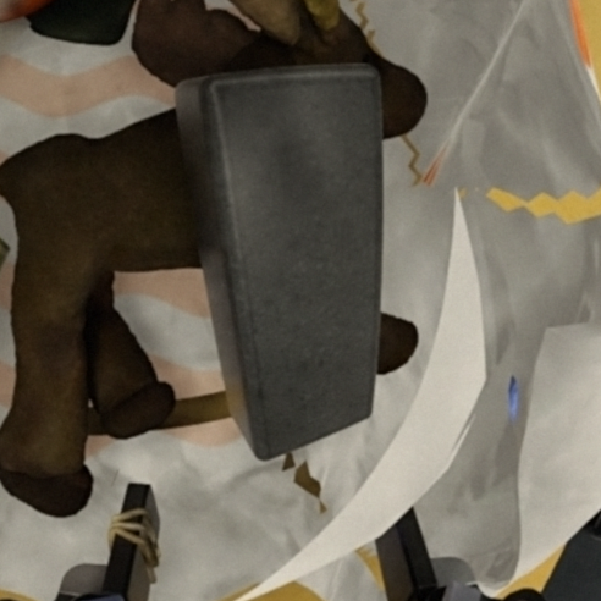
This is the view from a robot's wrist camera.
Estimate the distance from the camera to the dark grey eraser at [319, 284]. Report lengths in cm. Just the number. 12.2
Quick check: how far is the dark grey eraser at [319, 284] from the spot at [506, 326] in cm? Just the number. 10.1
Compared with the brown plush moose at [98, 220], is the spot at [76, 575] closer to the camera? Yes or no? Yes.
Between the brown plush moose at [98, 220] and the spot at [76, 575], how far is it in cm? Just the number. 9.8
